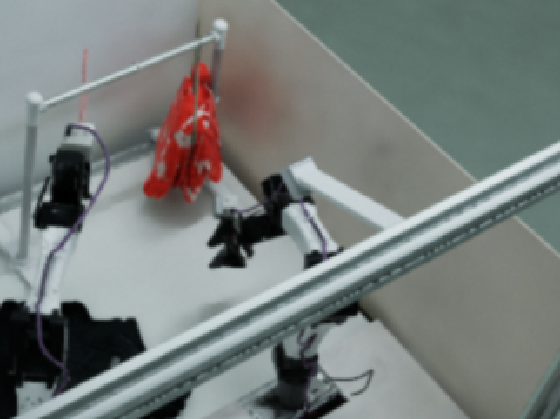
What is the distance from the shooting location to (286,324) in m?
1.032

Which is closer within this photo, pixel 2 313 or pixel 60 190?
pixel 60 190

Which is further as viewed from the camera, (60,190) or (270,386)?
(270,386)

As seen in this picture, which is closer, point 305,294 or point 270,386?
point 305,294

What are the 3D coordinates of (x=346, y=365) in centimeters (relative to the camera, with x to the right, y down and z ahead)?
(14.5, 33.9, 228.7)

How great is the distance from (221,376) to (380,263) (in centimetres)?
118.8

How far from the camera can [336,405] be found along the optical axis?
88.70 inches

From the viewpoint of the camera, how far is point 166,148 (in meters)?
2.342

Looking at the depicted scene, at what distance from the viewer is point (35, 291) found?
5.718ft

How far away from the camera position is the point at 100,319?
7.453 ft

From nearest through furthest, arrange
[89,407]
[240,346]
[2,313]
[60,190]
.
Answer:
[89,407], [240,346], [60,190], [2,313]

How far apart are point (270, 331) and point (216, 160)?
1409 millimetres

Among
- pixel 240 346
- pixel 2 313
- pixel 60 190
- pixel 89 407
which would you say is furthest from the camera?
pixel 2 313

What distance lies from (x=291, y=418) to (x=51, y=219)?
2.294ft

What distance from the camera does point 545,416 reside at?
2126mm

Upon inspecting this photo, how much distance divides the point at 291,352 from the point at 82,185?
0.523 meters

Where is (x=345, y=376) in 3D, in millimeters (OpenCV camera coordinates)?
(140, 359, 2267)

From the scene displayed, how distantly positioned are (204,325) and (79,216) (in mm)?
913

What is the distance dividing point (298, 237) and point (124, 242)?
611 millimetres

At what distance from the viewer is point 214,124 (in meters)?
2.347

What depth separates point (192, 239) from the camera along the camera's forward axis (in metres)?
2.470

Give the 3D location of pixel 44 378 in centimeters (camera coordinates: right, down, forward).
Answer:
(-39.9, 28.6, 177.0)

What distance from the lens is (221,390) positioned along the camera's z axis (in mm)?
2198
